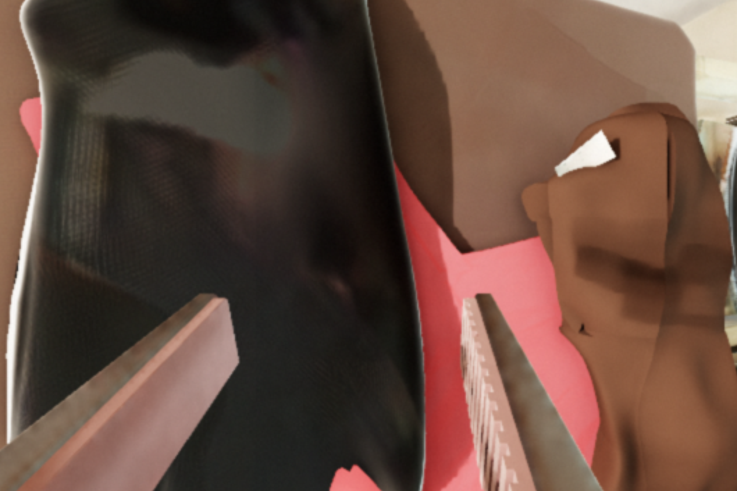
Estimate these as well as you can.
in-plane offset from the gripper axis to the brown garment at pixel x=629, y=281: 16 cm to the right / 6 cm down
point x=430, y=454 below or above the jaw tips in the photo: below
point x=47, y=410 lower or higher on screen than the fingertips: lower
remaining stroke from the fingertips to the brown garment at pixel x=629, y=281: 14 cm
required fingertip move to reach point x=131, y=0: 12 cm to the left / 10 cm up / 12 cm forward
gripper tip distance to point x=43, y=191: 18 cm
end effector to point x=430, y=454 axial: 10 cm
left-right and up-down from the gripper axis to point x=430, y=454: 3 cm to the right / 16 cm down
